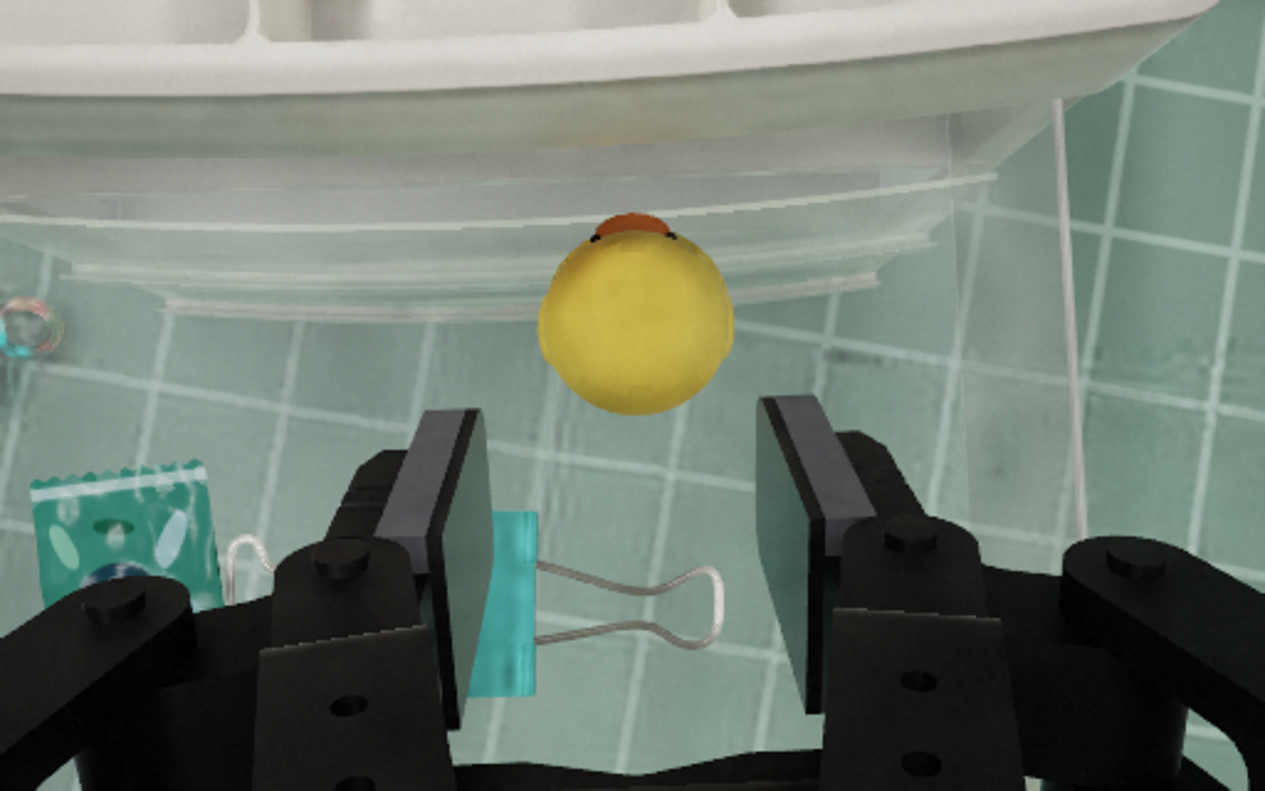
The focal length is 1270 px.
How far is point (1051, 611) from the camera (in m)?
0.112
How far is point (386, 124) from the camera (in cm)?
17.3
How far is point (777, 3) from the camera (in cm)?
18.8
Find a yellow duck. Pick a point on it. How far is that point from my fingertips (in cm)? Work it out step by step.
Where the fingertips would meet: at (623, 494), depth ~ 15.4 cm
Yellow duck: at (638, 347), depth ~ 21.4 cm
Ahead = object depth - fingertip depth = 21.4 - 15.4 = 6.0 cm
Right of the fingertips ~ 0.2 cm
Down from the fingertips ~ -2.0 cm
Straight-line distance = sqrt(ahead**2 + right**2 + down**2) = sqrt(6.0**2 + 0.2**2 + (-2.0)**2) = 6.3 cm
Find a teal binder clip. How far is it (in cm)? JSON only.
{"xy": [512, 527], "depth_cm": 23.7}
